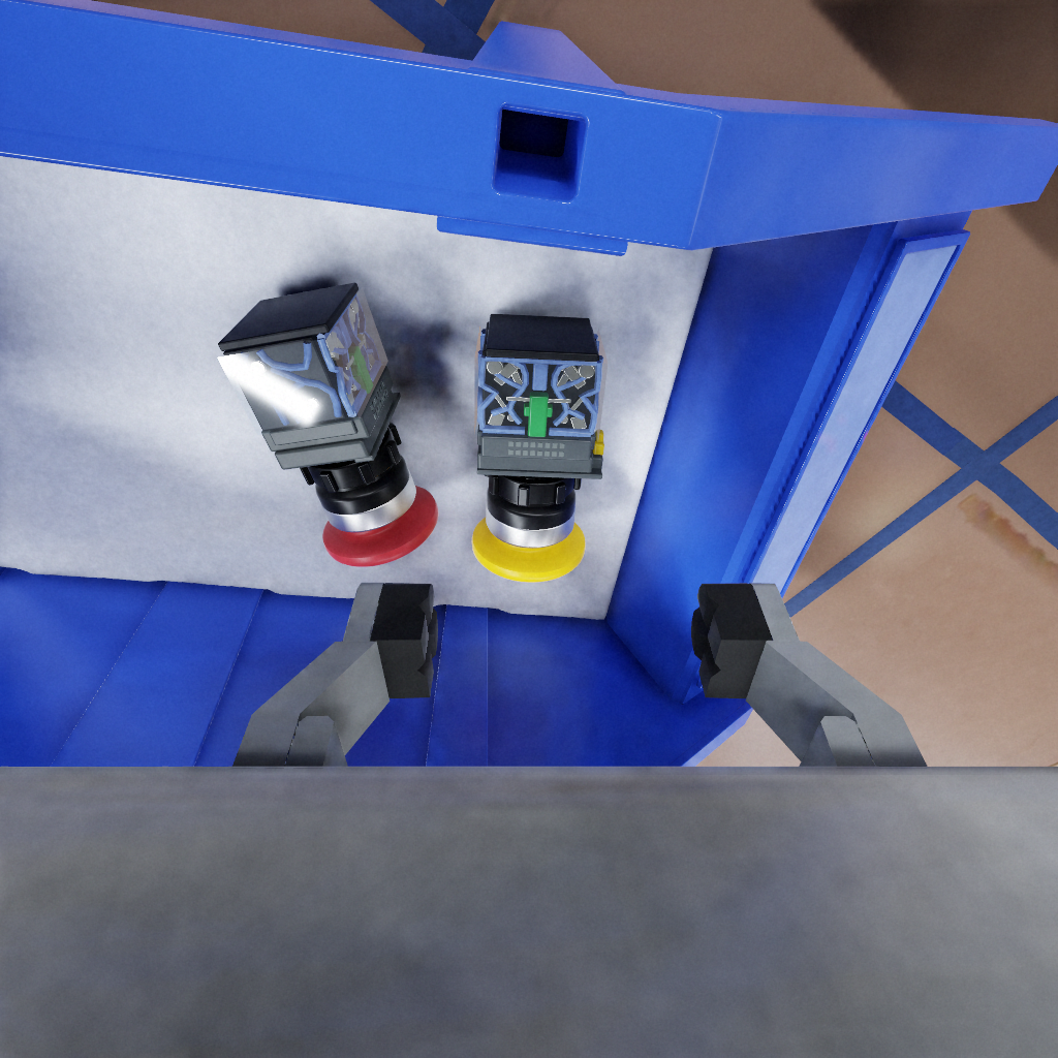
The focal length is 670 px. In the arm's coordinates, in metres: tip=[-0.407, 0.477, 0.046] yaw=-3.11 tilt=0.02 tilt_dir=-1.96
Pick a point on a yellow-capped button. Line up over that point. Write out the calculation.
Yellow-capped button: at (523, 419)
Where the gripper would land: (553, 444)
Offset right in the image ≈ -0.009 m
Offset up in the image ≈ 0.007 m
Image right, in the arm's axes = (cos(yaw), sin(yaw)) = (cos(-3.11), sin(-3.11)) = (-1.000, -0.032)
Image up, in the arm's axes = (-sin(yaw), cos(yaw)) = (0.032, -1.000)
Move = offset right × image right + offset up × image up = -0.009 × (-1.000, -0.032) + 0.007 × (0.032, -1.000) = (0.009, -0.007) m
New position = tip + move = (-0.407, 0.477) + (0.009, -0.007) = (-0.398, 0.470) m
Distance to move = √(0.009² + (-0.007)²) = 0.011 m
Lined up before moving (within 0.02 m)? 0.011 < 0.02, so yes
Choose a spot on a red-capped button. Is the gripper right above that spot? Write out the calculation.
Red-capped button: at (325, 427)
Where the gripper would land: (553, 444)
Offset right in the image ≈ -0.063 m
Offset up in the image ≈ 0.009 m
Image right, in the arm's axes = (cos(yaw), sin(yaw)) = (cos(-3.11), sin(-3.11)) = (-1.000, -0.032)
Image up, in the arm's axes = (-sin(yaw), cos(yaw)) = (0.032, -1.000)
Move = offset right × image right + offset up × image up = -0.063 × (-1.000, -0.032) + 0.009 × (0.032, -1.000) = (0.063, -0.007) m
New position = tip + move = (-0.407, 0.477) + (0.063, -0.007) = (-0.344, 0.470) m
Distance to move = √(0.063² + (-0.007)²) = 0.063 m
Lined up (within 0.02 m)? 0.063 ≥ 0.02, so no
